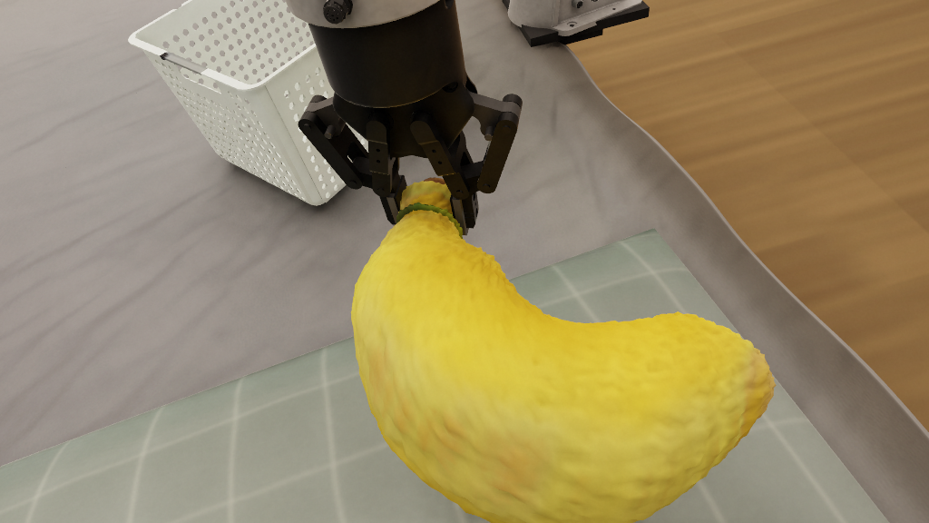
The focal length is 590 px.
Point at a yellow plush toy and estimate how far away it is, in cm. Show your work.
Location: (481, 347)
Edges: (353, 293), (704, 476)
Size in pixels = sqrt((704 - 353)^2 + (476 - 293)^2) = 396 px
True size: about 20.3 cm
Distance = focal length * true size / size in pixels = 590 * 20.3 / 396 = 30.2 cm
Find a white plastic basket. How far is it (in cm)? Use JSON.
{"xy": [291, 159], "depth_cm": 69.3}
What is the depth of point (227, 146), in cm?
79.8
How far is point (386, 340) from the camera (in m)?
0.304
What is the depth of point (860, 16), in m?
1.807
